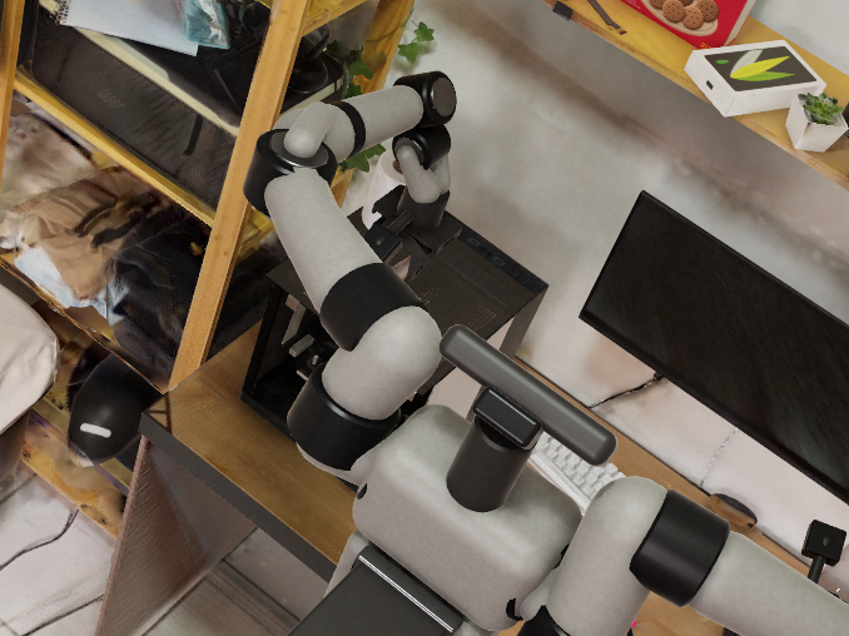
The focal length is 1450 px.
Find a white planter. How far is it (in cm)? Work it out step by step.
Location: (815, 130)
Edge pixels: (786, 122), (845, 122)
Apparent size = 845 - 786 = 59 px
Actual size ≈ 6.5 cm
Distance = focal length × actual size / apparent size = 1450 × 6.5 / 59 = 159.7 cm
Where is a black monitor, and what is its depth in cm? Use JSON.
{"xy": [668, 261], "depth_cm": 190.1}
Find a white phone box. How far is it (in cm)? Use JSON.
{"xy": [751, 87], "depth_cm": 167.2}
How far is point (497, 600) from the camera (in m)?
1.349
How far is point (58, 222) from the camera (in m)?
2.426
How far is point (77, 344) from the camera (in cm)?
261.1
